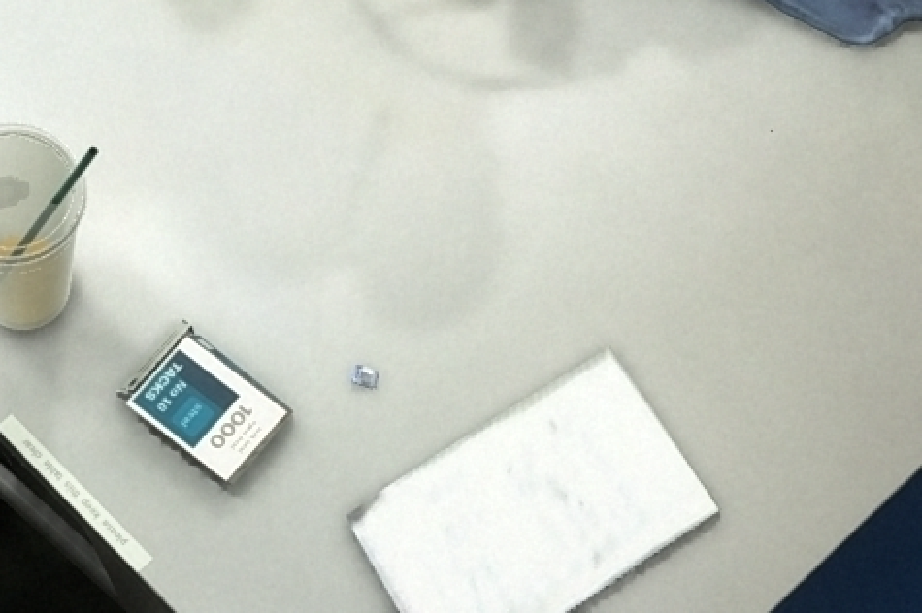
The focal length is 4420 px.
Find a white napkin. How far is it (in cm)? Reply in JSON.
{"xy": [618, 489], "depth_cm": 289.2}
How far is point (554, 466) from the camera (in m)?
2.899
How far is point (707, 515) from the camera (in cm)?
288.3
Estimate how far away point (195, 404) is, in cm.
289.9
